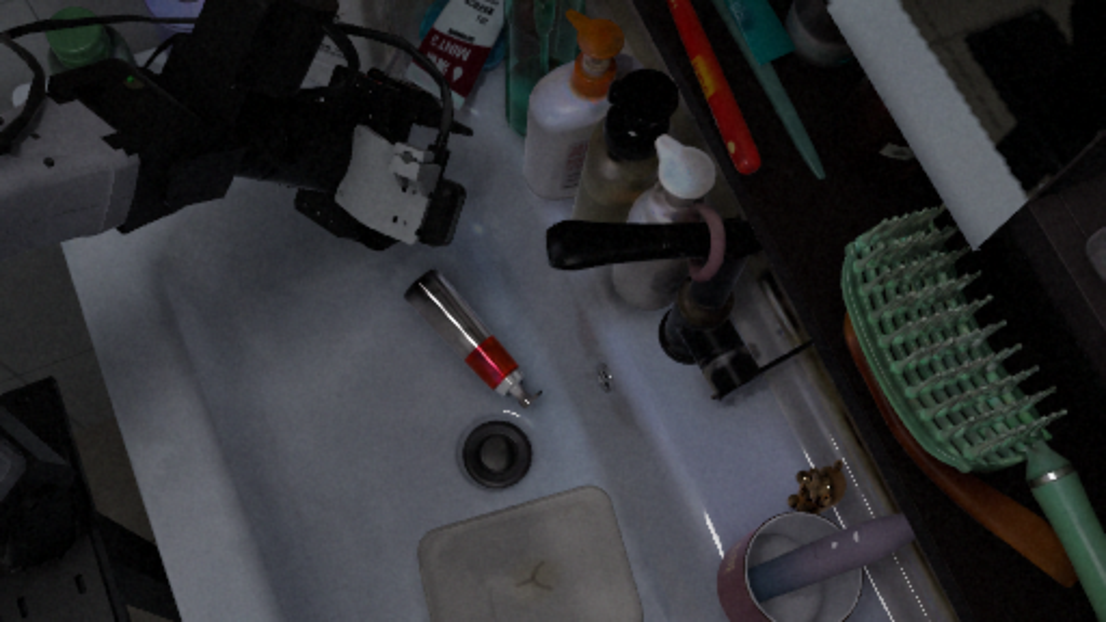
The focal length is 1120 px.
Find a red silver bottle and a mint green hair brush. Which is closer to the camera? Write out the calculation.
Red silver bottle: pixel (506, 374), depth ≈ 100.0 cm
Mint green hair brush: pixel (1066, 484), depth ≈ 48.2 cm
Depths: 48.2 < 100.0
Closer: mint green hair brush
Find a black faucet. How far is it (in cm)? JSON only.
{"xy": [694, 344], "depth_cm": 84.3}
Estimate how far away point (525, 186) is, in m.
0.96
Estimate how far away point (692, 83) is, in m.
0.59
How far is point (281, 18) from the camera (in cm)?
61.0
